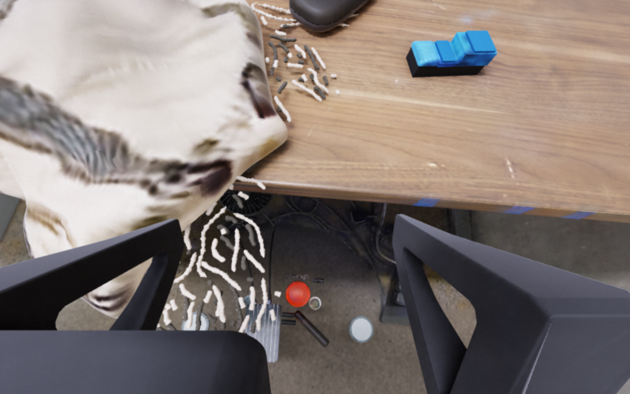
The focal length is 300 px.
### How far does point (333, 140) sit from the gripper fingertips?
Roughly 0.187 m.

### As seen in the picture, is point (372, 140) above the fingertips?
Yep.

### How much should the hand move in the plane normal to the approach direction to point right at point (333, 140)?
0.030 m right / 0.022 m down.

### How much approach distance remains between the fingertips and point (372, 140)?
Roughly 0.189 m.

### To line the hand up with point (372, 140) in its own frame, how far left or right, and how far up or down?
0.070 m right / 0.024 m down.

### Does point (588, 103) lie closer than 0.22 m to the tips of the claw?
Nope.

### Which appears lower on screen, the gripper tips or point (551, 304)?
Point (551, 304).

